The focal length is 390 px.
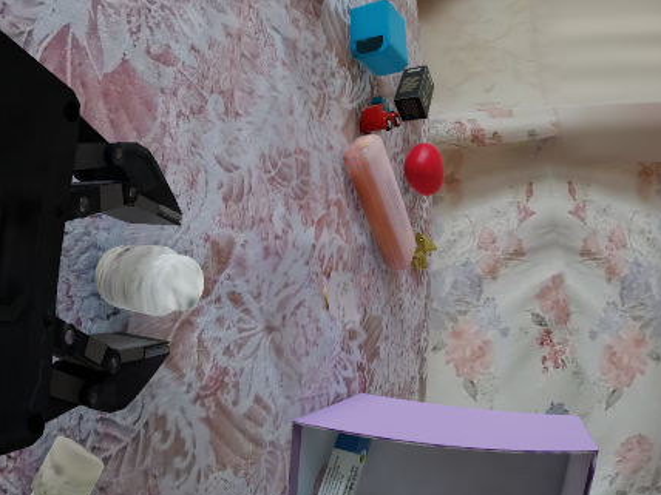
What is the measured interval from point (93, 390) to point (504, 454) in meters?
0.371

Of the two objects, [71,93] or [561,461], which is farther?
[561,461]

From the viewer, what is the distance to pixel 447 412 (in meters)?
0.334

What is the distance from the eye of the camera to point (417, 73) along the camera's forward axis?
0.502 metres

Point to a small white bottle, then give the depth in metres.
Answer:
(159, 266), 0.136 metres

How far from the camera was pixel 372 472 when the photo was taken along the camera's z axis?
0.373 m

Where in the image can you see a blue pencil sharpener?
[382, 26]

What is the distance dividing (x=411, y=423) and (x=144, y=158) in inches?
11.26

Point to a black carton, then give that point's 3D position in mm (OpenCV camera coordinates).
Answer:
(413, 84), at (114, -224, 489)

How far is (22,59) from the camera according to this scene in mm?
51

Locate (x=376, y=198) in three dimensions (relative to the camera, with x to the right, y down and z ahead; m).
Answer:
(0.045, -0.049, 0.378)

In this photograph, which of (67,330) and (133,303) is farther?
(133,303)

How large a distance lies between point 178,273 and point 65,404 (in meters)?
0.064

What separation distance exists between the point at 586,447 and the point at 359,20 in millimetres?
459

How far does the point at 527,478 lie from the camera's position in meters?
0.305

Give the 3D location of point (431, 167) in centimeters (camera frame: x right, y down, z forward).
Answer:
(13.0, -10.3, 47.7)

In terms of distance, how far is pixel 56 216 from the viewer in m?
0.069

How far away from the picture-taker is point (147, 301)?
0.460 feet

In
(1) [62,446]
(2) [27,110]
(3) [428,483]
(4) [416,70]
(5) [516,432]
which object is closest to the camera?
(2) [27,110]

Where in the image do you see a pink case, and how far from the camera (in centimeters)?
(400, 238), 40.7 centimeters

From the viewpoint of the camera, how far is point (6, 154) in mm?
53
